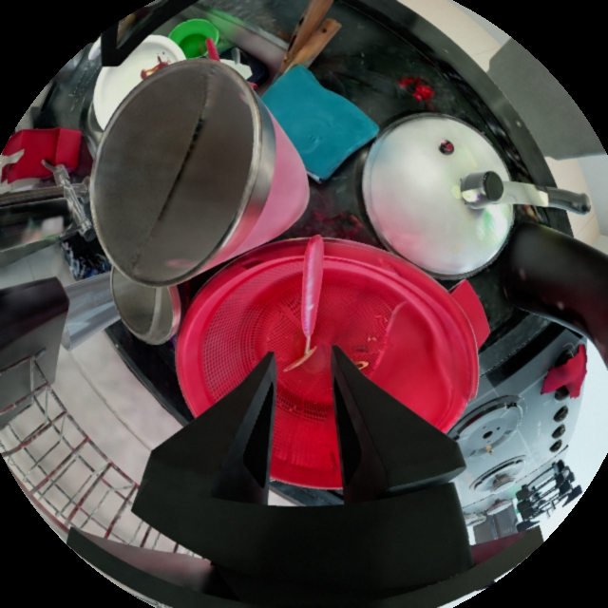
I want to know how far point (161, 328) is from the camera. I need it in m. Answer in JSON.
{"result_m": 0.184}
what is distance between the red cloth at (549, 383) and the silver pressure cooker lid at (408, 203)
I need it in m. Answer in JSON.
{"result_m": 0.333}
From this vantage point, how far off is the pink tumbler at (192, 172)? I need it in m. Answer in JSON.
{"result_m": 0.128}
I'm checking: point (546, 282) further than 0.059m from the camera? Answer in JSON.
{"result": true}
